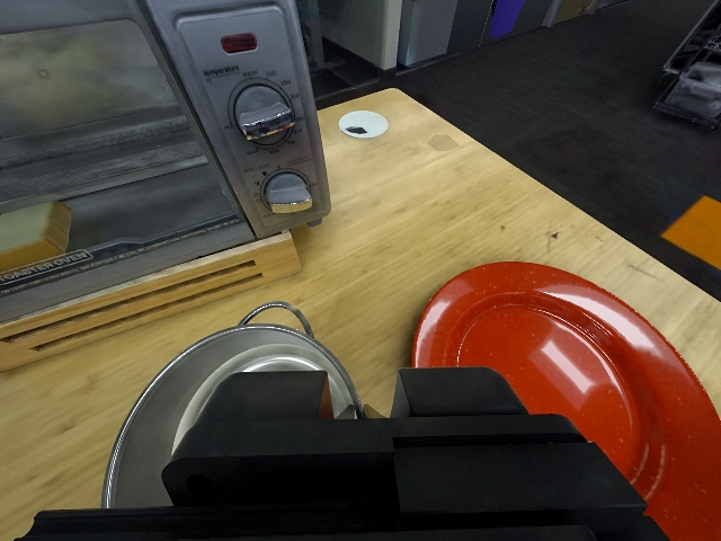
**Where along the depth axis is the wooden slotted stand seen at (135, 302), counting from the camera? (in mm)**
The wooden slotted stand seen at (135, 302) sits about 253 mm away.

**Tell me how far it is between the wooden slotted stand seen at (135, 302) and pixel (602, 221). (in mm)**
Estimated: 2031 mm.

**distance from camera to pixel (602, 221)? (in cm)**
That's 150.0 cm.

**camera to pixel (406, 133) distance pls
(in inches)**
About 19.0 in.

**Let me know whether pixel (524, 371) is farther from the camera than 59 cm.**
no

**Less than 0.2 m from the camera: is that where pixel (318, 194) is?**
no

